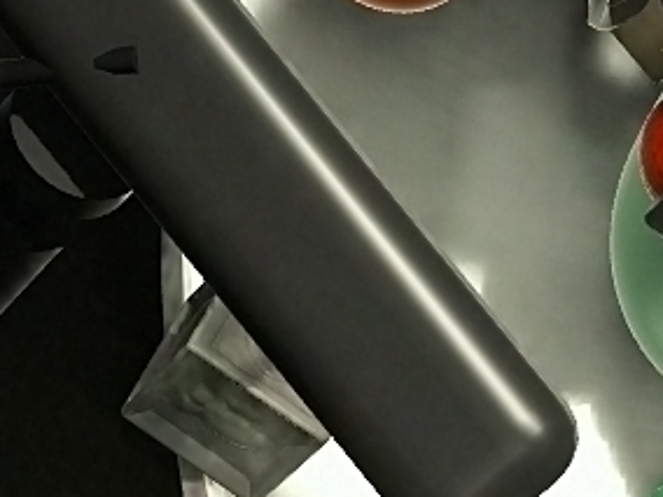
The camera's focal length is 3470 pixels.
the depth at the spot at <538, 234>? Answer in a sentence.
From the viewpoint of this photo, the spot at <538, 234> is 1.24 m away.
Which one is more in the foreground, the spot at <540, 171> or the spot at <199, 180>? Answer in a sentence.
Comparing the spot at <540, 171> with the spot at <199, 180>, the nearer to the camera is the spot at <199, 180>.
Tell me if the spot at <271, 491> is nearer to the camera than 0.47 m. Yes or no?
no
